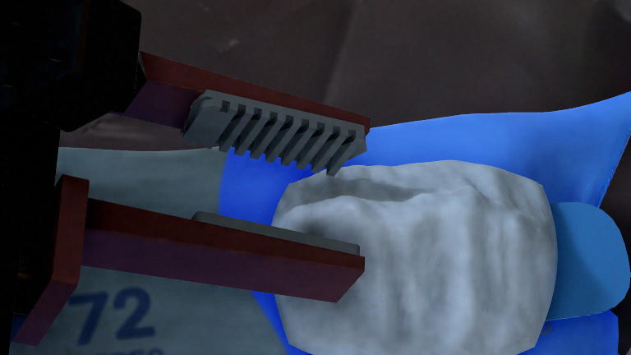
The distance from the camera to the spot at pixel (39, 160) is 54.0 cm.
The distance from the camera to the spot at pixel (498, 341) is 58.9 cm.
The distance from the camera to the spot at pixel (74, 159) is 62.0 cm.
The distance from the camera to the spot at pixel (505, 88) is 69.9 cm.
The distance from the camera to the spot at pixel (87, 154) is 62.3 cm.
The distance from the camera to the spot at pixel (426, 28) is 70.7 cm.
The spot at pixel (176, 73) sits 57.2 cm from the camera.
